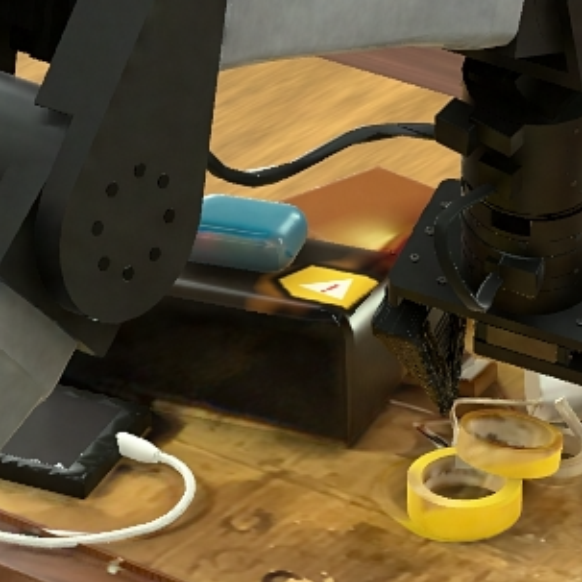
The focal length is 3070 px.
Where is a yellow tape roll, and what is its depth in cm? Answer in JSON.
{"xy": [485, 431], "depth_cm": 134.1}
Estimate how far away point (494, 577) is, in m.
1.275
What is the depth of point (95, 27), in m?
0.897
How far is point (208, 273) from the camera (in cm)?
136.1
